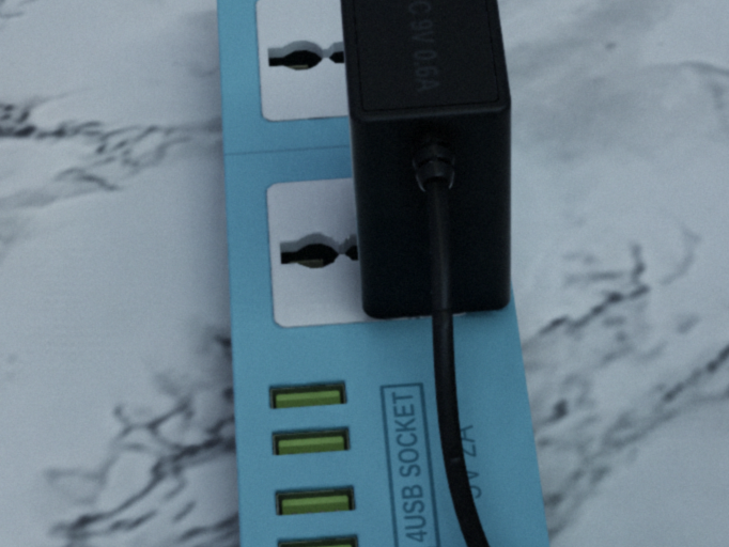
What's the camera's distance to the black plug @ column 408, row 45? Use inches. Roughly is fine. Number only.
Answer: 16
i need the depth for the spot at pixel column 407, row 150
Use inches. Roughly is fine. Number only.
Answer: 16
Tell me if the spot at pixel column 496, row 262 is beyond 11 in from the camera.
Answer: Yes
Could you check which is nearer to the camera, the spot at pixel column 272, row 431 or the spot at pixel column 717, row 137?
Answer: spot at pixel column 272, row 431
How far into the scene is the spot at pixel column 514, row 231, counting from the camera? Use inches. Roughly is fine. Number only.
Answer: 19
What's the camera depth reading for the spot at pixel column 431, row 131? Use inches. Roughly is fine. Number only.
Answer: 15
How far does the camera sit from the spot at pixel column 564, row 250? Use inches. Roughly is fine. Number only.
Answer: 19
